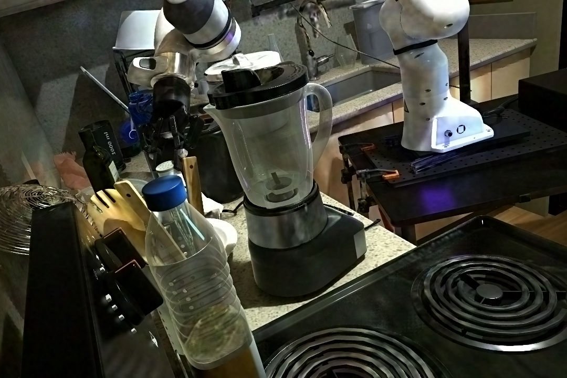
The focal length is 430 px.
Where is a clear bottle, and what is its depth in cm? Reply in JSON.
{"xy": [198, 292], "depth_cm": 42.2}
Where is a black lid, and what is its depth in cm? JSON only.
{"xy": [267, 84], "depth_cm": 58.0}
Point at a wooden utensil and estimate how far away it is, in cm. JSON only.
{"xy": [136, 202], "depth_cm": 58.5}
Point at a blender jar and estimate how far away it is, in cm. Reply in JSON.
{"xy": [264, 137], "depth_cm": 60.5}
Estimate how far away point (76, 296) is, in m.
0.29
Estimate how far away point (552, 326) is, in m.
0.48
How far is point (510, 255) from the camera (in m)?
0.62
